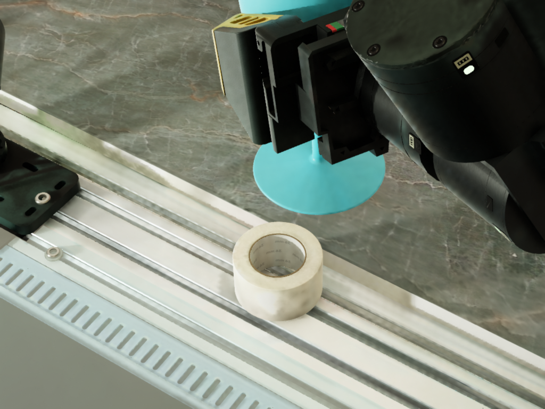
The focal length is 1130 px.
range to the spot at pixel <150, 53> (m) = 1.04
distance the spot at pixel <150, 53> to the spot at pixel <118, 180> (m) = 0.15
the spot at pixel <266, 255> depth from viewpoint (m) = 0.85
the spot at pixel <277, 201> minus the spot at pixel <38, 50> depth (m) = -0.42
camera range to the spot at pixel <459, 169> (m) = 0.43
